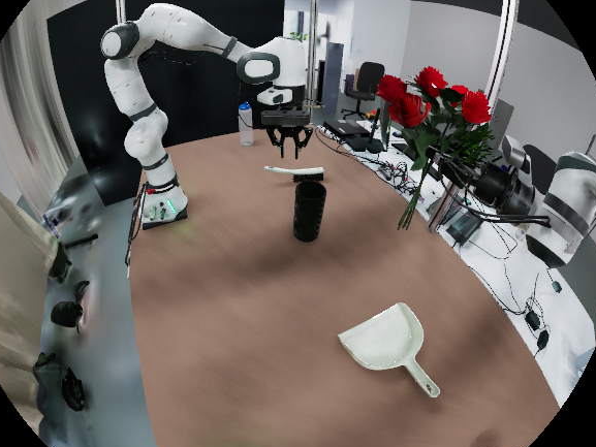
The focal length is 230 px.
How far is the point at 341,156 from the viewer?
4.119 ft

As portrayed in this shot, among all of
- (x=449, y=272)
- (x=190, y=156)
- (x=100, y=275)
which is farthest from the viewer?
(x=100, y=275)

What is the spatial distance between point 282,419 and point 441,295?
2.040 feet

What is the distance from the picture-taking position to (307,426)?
399mm

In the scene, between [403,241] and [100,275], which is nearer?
[403,241]

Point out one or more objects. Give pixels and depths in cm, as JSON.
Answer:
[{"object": "dustpan", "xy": [388, 338], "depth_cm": 56.8}, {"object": "clear water bottle", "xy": [247, 112], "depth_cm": 112.5}, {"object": "computer monitor", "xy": [375, 142], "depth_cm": 140.4}, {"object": "white brush", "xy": [313, 174], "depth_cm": 103.7}]

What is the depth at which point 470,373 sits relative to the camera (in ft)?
1.52

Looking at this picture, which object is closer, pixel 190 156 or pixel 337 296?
pixel 337 296

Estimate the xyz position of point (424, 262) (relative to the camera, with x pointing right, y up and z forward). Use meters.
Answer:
(0.467, -0.148, 0.763)

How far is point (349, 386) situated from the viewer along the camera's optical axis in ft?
1.56

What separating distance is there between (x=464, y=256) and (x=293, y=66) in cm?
93.6

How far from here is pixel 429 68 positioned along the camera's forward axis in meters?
0.29

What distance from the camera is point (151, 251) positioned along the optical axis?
71.6cm

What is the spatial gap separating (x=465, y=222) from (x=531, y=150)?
1195mm

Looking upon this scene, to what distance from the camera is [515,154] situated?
0.745 feet

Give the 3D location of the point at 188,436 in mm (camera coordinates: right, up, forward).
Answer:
(-252, -517, 341)

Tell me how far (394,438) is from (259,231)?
0.79 m

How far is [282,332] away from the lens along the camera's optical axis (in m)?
0.57
